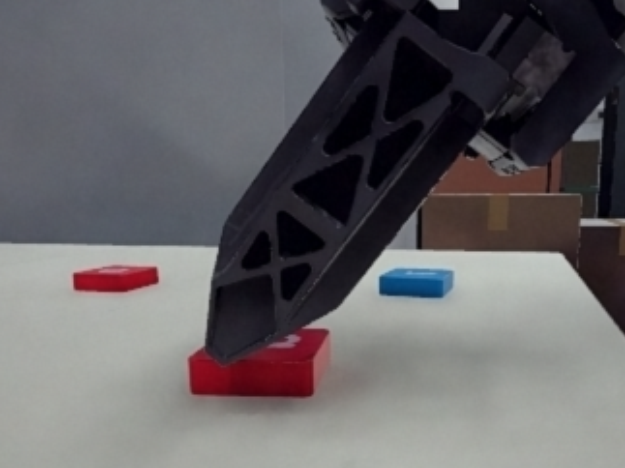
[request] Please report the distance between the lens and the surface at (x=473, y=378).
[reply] 136 mm.
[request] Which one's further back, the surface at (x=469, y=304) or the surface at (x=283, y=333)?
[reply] The surface at (x=469, y=304).
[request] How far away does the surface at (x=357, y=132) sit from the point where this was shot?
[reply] 102 mm.
